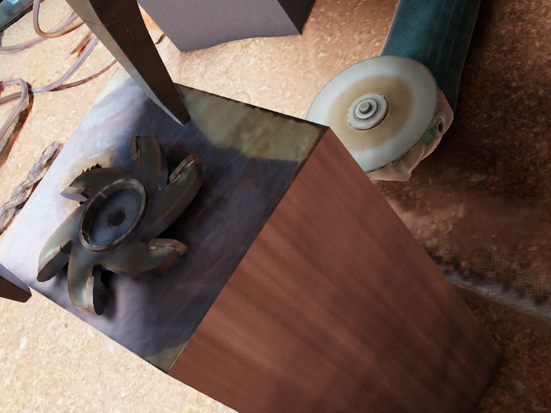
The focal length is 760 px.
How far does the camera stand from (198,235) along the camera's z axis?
28.0cm

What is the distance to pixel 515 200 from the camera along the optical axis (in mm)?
490

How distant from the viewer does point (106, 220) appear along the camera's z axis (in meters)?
0.298

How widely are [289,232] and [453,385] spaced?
17.5cm

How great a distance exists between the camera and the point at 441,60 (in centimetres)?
51.8

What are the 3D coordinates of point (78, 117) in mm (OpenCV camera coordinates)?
(-205, -92, 789)

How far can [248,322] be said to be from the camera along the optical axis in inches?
10.77

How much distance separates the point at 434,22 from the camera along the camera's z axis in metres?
0.529

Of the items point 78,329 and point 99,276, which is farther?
point 78,329

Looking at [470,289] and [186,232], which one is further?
[470,289]

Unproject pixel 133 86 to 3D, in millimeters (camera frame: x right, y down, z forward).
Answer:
(-66, -56, 352)

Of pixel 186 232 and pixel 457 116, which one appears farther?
pixel 457 116

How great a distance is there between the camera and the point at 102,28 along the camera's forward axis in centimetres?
26.7

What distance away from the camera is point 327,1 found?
682mm

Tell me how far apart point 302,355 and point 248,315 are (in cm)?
4.0

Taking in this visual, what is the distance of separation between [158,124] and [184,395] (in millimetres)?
260

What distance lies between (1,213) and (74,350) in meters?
0.211

